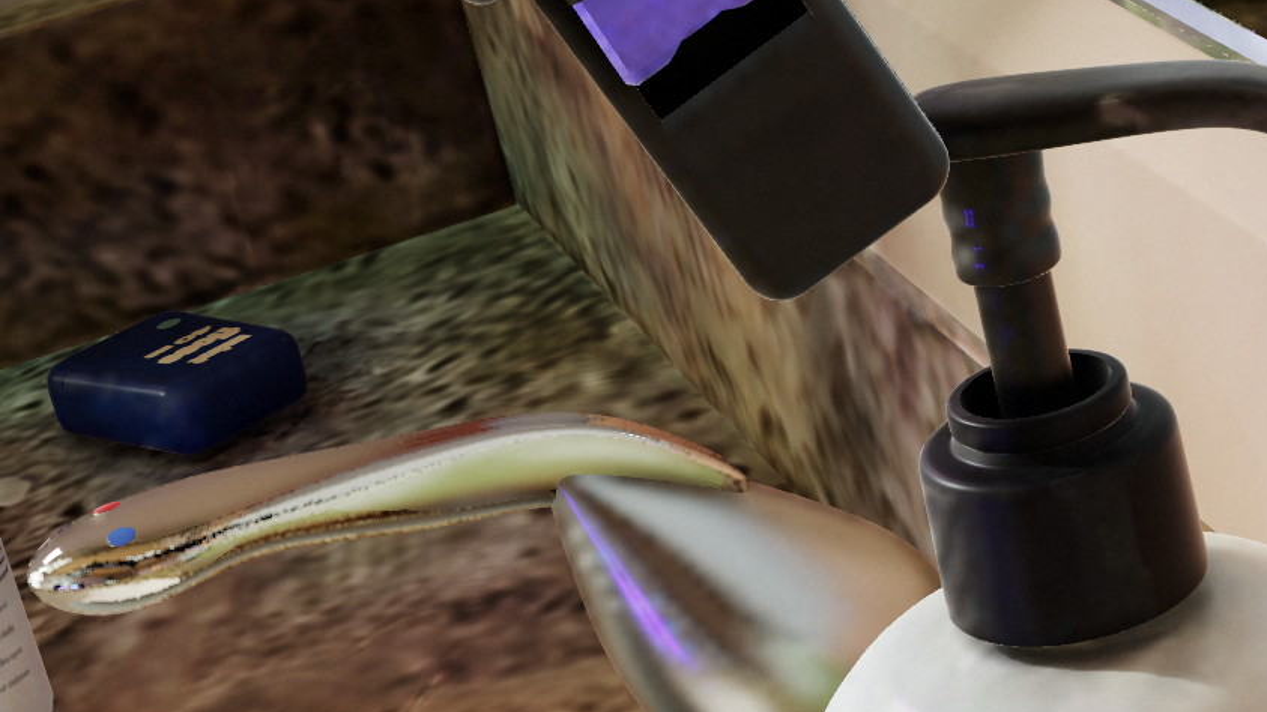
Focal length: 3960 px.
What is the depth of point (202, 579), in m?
0.51
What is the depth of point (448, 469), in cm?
51.8
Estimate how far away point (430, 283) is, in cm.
93.6
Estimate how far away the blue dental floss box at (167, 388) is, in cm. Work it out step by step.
True size ≈ 5.4 cm
Endpoints: (73, 434), (285, 332)
Size in pixels = √((285 - 73)² + (434 - 332)²) = 235 px
Distance from the camera = focal length × true size / size in pixels = 3960 × 5.4 / 235 = 91.0 cm
